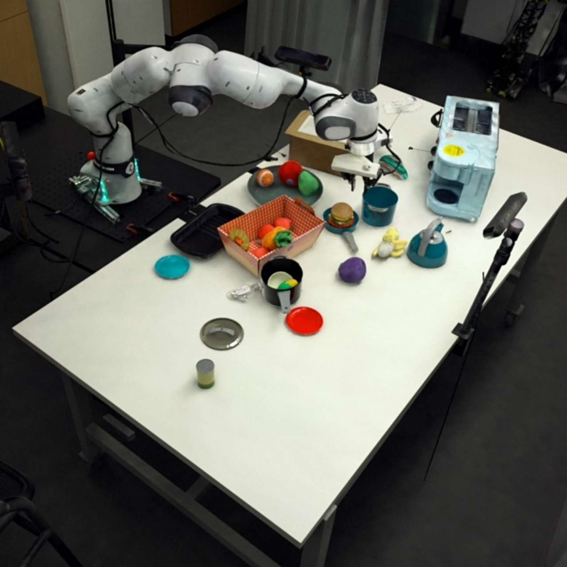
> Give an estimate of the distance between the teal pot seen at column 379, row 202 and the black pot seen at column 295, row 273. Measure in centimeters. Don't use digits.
Forty-eight centimetres
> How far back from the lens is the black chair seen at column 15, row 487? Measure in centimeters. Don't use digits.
One hundred seventy centimetres
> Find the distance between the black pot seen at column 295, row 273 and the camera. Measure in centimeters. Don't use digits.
One hundred eighty-one centimetres
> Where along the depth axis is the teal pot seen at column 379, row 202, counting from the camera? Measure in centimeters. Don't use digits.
Two hundred twelve centimetres
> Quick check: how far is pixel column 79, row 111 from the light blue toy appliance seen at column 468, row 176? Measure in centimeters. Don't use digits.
One hundred fifteen centimetres
